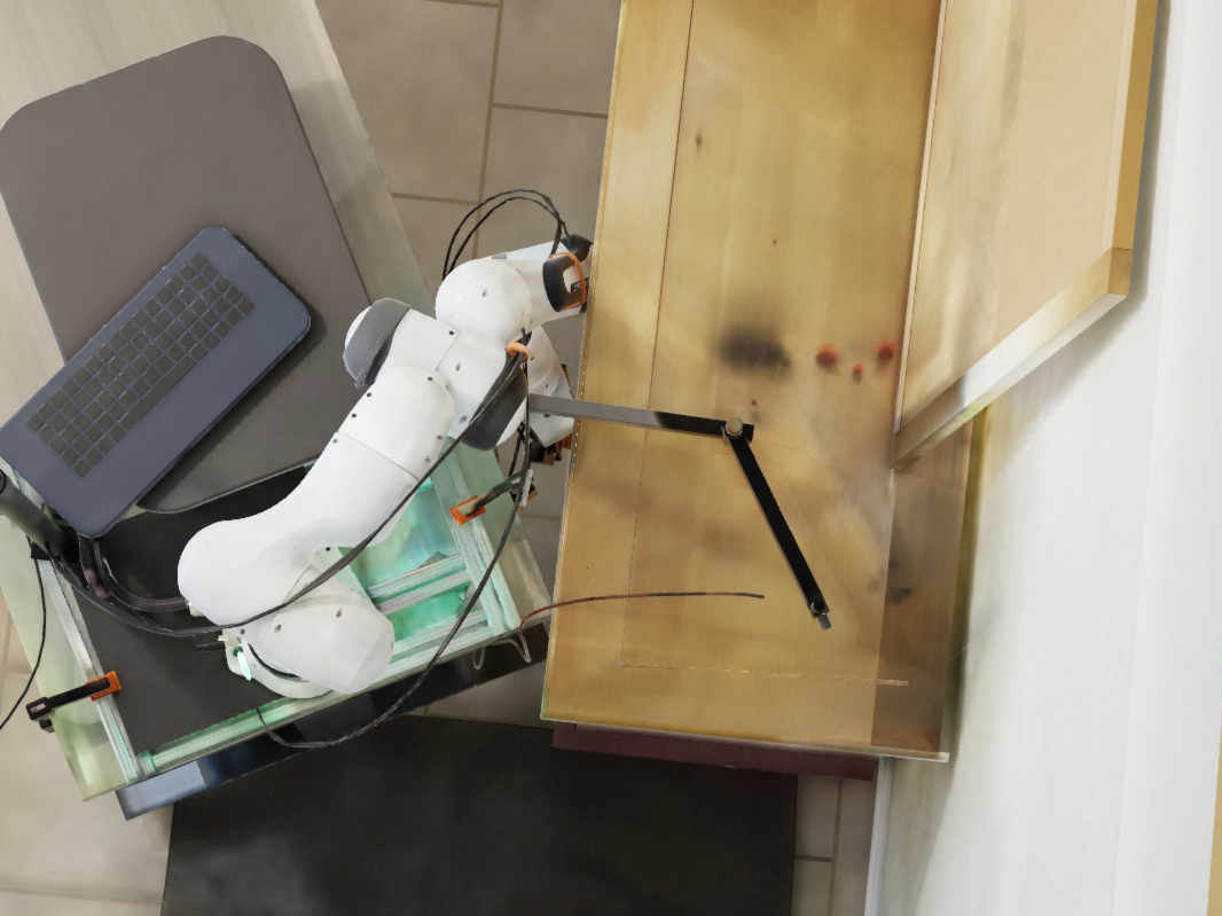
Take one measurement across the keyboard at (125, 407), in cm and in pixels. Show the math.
Real span ≈ 37.0 cm
Edge pixels: (39, 495), (265, 268)
Apparent span = √((265 - 39)² + (495 - 268)²) = 320 px
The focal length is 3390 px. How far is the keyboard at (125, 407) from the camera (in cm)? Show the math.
Depth = focal length · real span / apparent span = 3390 · 37.0 / 320 = 392.0 cm
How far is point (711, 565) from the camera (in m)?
4.027
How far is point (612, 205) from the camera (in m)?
4.086
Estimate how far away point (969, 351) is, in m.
3.639
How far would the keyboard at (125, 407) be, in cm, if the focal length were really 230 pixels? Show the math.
Depth = focal length · real span / apparent span = 230 · 37.0 / 320 = 26.6 cm
